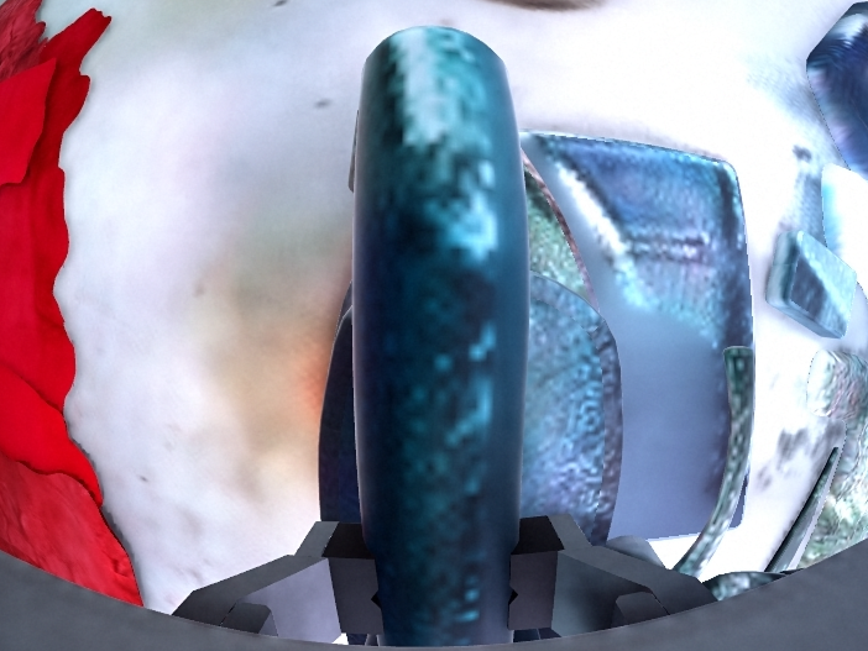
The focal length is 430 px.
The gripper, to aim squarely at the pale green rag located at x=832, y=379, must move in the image up.
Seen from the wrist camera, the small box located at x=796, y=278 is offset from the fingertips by 19 cm to the right.
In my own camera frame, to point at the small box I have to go up.
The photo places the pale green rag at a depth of 19 cm.
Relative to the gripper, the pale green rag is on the right.
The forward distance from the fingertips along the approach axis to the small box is 9 cm.
